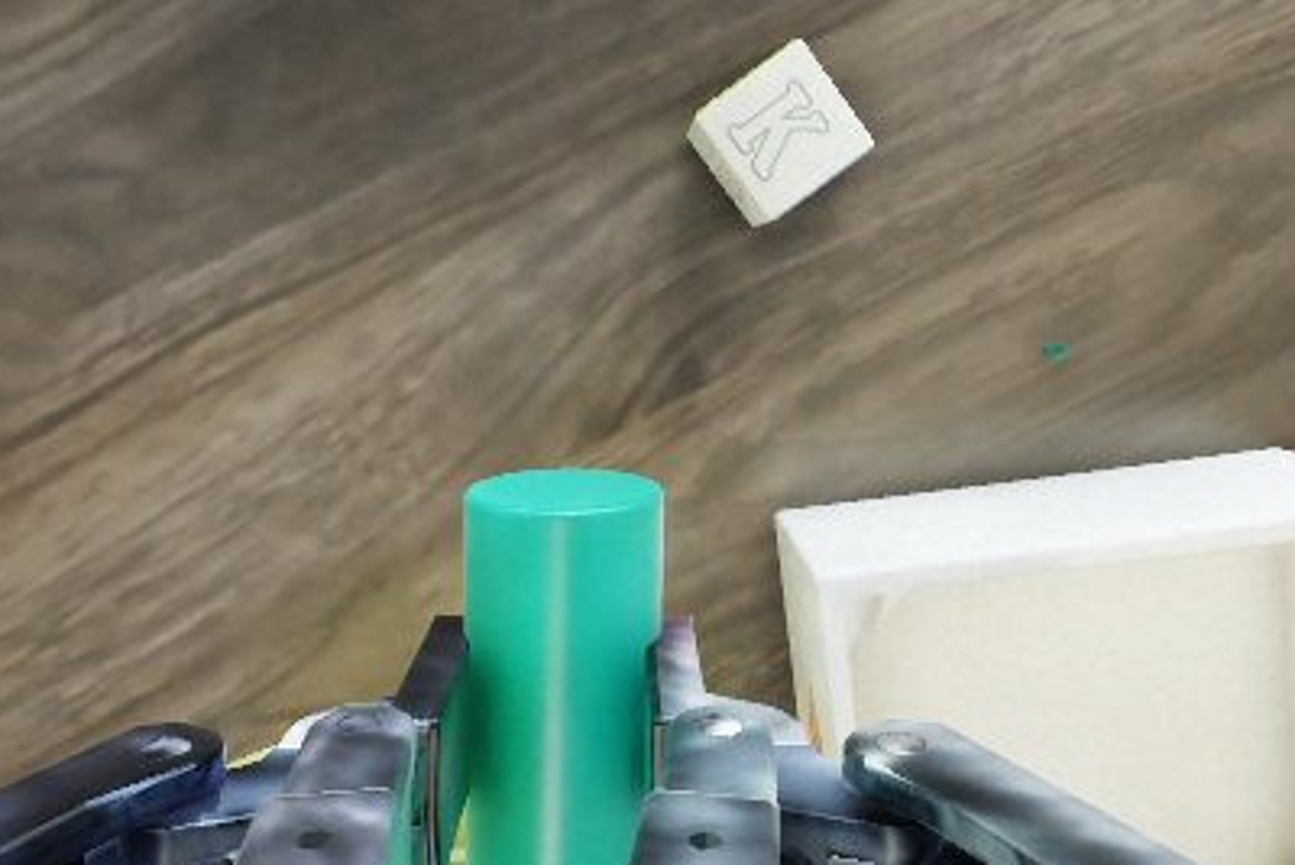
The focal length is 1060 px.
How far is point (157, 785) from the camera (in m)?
0.10
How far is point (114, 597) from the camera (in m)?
0.28
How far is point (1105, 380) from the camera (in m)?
0.27
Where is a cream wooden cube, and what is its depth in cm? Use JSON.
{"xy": [775, 163], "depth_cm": 23.6}
